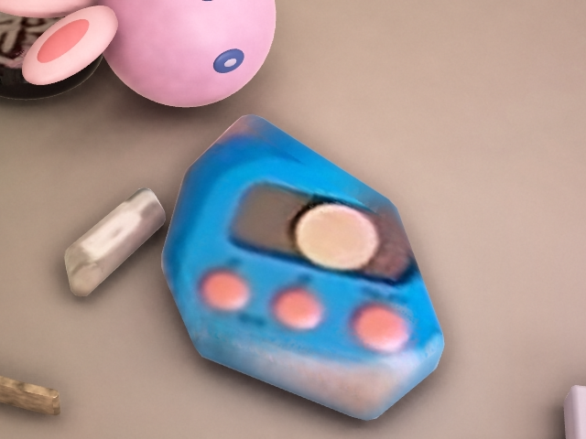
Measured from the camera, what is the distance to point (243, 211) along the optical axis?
0.937ft

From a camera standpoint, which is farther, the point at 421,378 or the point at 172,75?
the point at 172,75

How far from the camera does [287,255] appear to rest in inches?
10.95

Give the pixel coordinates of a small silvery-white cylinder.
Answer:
(103, 251)

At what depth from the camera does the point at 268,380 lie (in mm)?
268

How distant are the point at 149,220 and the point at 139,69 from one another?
42 millimetres

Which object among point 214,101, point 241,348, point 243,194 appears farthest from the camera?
point 214,101

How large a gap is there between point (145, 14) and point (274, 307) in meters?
0.09

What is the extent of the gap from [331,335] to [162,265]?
0.05 m

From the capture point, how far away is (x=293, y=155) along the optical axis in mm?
300

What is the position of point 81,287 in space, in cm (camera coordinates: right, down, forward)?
(-5.2, 1.7, 28.0)

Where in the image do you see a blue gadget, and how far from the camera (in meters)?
[321, 311], 0.269 meters

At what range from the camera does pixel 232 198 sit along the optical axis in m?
0.29

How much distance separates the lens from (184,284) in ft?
0.89

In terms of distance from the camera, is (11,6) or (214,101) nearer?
(11,6)

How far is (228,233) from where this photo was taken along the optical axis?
0.28 metres

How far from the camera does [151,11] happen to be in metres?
0.30

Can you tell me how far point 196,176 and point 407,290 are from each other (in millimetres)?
62

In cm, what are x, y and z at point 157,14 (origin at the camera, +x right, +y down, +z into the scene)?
(-3.5, -5.4, 29.7)
